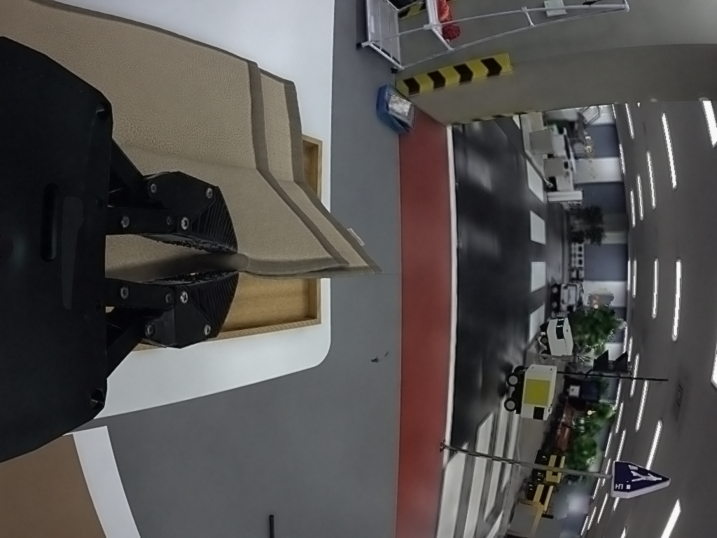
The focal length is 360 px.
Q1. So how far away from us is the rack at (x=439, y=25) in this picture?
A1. Around 160.9 cm.

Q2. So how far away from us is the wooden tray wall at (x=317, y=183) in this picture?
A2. Around 48.6 cm.

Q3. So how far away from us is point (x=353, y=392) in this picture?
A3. Around 186.7 cm.

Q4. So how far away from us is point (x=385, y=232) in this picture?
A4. Around 210.4 cm.

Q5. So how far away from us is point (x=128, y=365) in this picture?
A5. Around 30.5 cm.

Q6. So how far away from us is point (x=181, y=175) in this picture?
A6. Around 12.7 cm.

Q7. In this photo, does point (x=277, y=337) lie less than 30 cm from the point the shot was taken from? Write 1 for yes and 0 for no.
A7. 0

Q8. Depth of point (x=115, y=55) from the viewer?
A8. It's 25.1 cm away.

